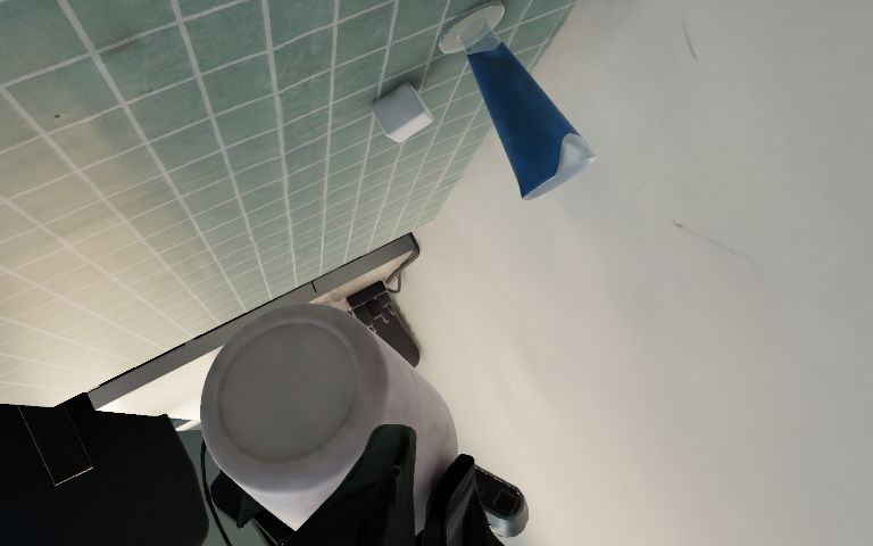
**Question:** How should the jaws travel relative to themselves to get to the white block in millimetres? Use a full sentence.
**Answer:** Relative to the jaws and in their own frame, the white block is 83mm to the left, 31mm up and 390mm forward.

**Question:** Would a 150mm advance of the TCP along its approach vector fall short of the spot at pixel column 723, row 166? Answer yes or no.
**Answer:** Yes

**Question:** On which side, left or right, of the fingers is the spot at pixel column 238, row 184? Use a full sentence.
**Answer:** To bring the tool in line with the spot at pixel column 238, row 184, nudge it left.

